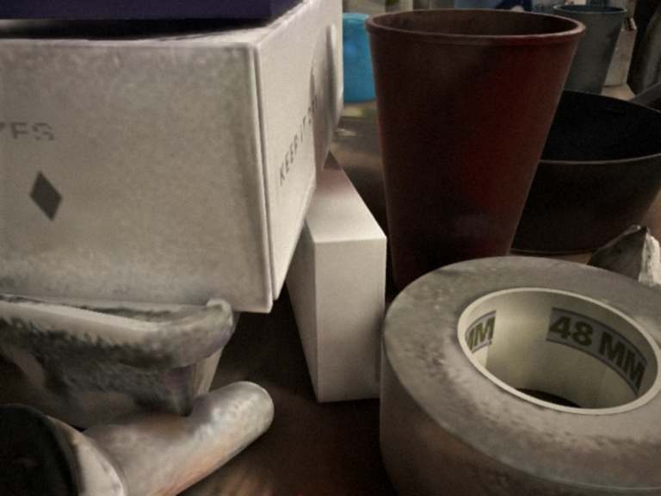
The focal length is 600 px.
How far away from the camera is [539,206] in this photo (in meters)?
0.324

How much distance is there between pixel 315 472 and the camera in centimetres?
20.9

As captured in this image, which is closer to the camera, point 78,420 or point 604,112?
point 78,420

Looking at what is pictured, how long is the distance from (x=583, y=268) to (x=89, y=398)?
0.190 meters

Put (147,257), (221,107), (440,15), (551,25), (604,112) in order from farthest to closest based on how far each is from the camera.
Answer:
(604,112) → (440,15) → (551,25) → (147,257) → (221,107)

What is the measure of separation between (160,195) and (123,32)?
0.075 m

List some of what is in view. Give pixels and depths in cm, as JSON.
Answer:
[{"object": "dark red cup", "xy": [469, 147], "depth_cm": 24.5}]

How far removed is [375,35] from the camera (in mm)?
247

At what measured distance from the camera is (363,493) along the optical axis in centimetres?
20.1

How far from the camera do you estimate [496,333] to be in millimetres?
229

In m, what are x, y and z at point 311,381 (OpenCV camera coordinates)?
(-0.008, 0.055, 0.248)

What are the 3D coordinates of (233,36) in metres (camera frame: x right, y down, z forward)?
(-0.026, -0.056, 0.161)

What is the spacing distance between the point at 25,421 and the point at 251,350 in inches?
4.69

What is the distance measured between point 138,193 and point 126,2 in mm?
57

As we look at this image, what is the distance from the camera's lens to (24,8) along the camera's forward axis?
0.175 meters

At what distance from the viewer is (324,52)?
0.872ft

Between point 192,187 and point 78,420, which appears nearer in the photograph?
point 192,187

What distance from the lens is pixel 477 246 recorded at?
0.274 metres
